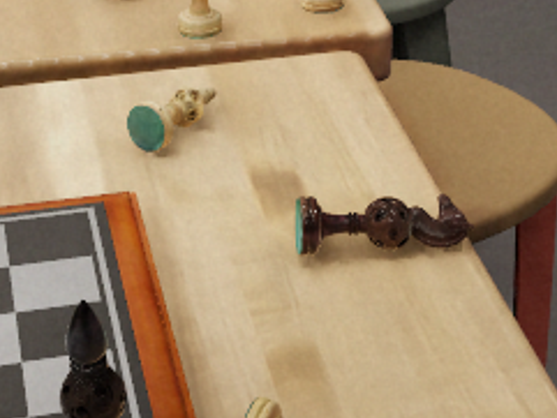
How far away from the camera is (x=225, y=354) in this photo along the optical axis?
0.793m

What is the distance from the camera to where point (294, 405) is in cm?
75.9

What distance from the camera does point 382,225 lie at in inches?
33.47

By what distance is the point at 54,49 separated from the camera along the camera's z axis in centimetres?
107.1

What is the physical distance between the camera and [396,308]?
82.2 centimetres

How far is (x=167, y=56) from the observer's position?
3.514ft

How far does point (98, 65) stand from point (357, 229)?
11.01 inches

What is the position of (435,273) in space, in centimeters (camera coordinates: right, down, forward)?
(8.0, 3.3, 84.7)

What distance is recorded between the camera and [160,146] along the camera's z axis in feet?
3.111

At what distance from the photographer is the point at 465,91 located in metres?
1.647

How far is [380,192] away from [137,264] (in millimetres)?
157

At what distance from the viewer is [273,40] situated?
42.58 inches

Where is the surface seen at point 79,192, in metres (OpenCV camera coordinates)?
(-0.108, -0.009, 0.921)

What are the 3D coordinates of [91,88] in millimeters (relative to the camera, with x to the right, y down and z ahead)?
(-114, -73, 1026)
